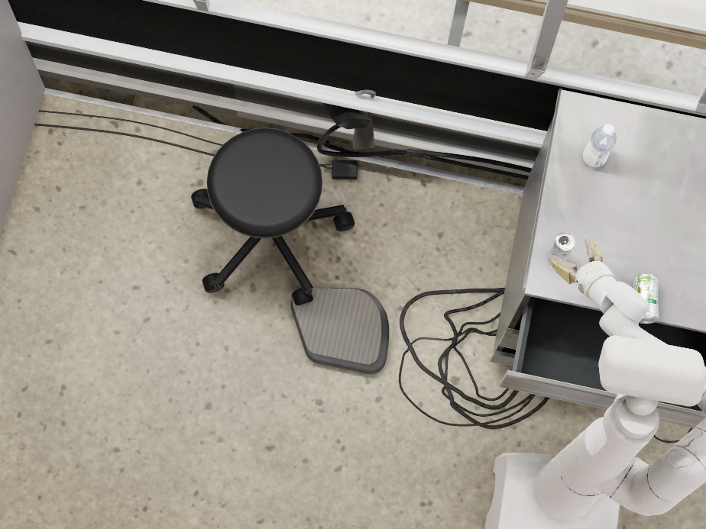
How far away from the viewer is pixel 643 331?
3.447 metres

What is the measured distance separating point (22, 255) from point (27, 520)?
2.797 feet

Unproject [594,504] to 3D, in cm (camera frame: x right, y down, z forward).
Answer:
(70.7, 70.3, 413.9)

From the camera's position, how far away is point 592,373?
3925 mm

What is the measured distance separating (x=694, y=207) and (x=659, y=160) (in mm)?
160

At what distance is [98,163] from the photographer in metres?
4.687

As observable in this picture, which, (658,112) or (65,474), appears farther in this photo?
(65,474)

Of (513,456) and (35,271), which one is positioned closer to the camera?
(513,456)

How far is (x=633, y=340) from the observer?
3221 mm

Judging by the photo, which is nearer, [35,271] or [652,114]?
[652,114]

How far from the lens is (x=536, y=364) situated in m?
3.928

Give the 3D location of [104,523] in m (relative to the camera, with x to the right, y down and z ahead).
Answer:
(-0.760, 0.791, 4.335)

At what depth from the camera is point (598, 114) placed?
12.789 feet

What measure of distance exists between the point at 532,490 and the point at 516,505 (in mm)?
66

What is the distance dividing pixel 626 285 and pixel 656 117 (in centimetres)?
63.8

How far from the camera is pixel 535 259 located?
12.354 feet

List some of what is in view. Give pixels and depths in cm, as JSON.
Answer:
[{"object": "clear plastic water bottle", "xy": [602, 143], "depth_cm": 370.2}]

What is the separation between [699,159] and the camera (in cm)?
386.7
